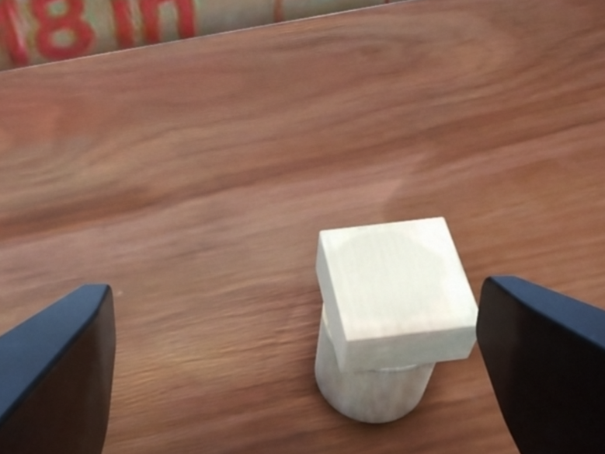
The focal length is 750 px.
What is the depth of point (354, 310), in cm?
15.9
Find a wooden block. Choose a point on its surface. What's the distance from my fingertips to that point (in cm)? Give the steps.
Where the fingertips would meet: pixel (296, 314), depth ≈ 11.3 cm
Wooden block: pixel (420, 302), depth ≈ 15.9 cm
Forward = object depth − fingertip depth = 15.9 − 11.3 = 4.6 cm
Right of the fingertips ≈ 3.1 cm
Down from the fingertips ≈ 0.1 cm
Total distance = √(forward² + right² + down²) = √(4.6² + 3.1² + 0.1²) = 5.5 cm
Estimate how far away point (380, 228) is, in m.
0.17
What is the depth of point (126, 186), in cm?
24.3
